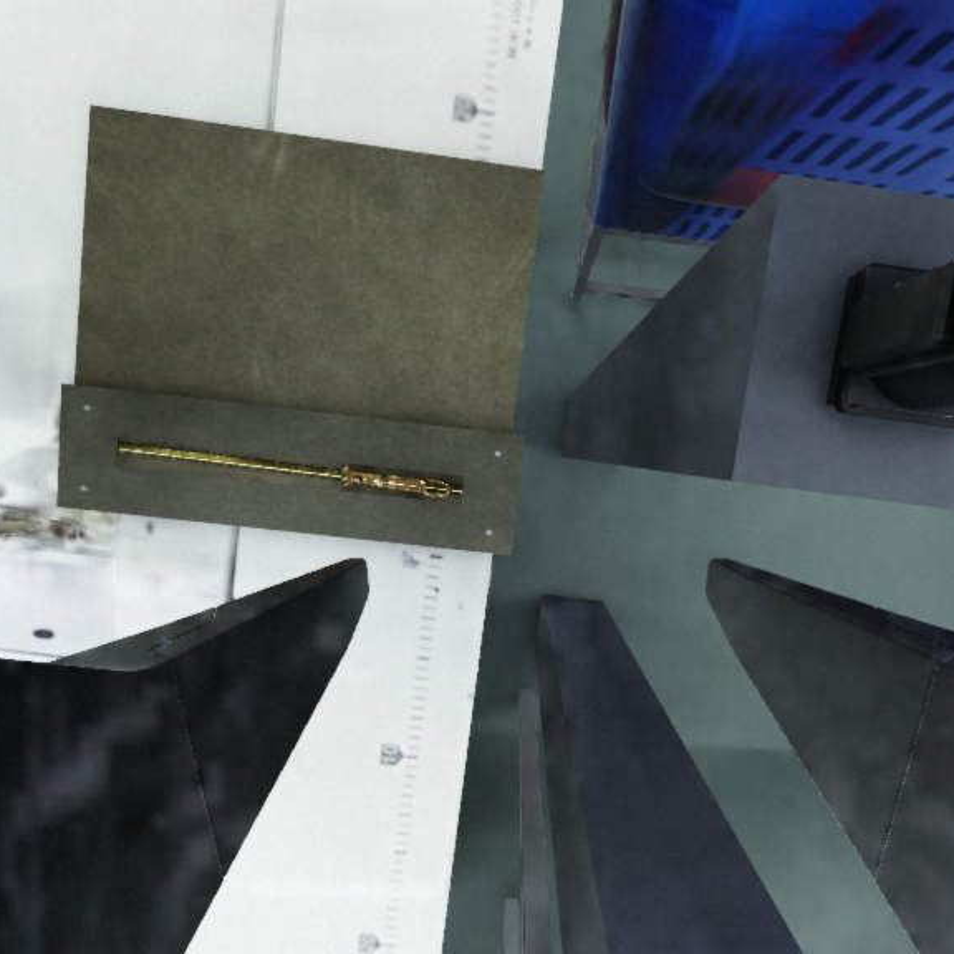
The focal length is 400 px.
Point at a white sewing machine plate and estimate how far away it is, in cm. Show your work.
Position in the image: (2, 595)
Edge pixels: (37, 649), (46, 551)
Size in pixels = sqrt((46 - 37)^2 + (649 - 551)^2) = 98 px
Actual size ≈ 4.7 cm
Depth = focal length * actual size / size in pixels = 400 * 4.7 / 98 = 19.2 cm
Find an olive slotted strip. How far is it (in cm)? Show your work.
Position in the image: (163, 416)
Edge pixels: (59, 445), (518, 496)
Size in pixels = sqrt((518 - 59)^2 + (496 - 445)^2) = 462 px
Actual size ≈ 20.5 cm
Depth = focal length * actual size / size in pixels = 400 * 20.5 / 462 = 17.7 cm
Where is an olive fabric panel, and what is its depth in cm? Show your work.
Position in the image: (380, 257)
Edge pixels: (82, 244), (528, 300)
Size in pixels = sqrt((528 - 82)^2 + (300 - 244)^2) = 450 px
Actual size ≈ 19.6 cm
Depth = focal length * actual size / size in pixels = 400 * 19.6 / 450 = 17.4 cm
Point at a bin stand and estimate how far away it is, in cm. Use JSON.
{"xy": [585, 265], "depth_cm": 67.9}
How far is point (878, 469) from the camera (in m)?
0.190
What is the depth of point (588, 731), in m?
0.479
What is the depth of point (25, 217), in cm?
17.5
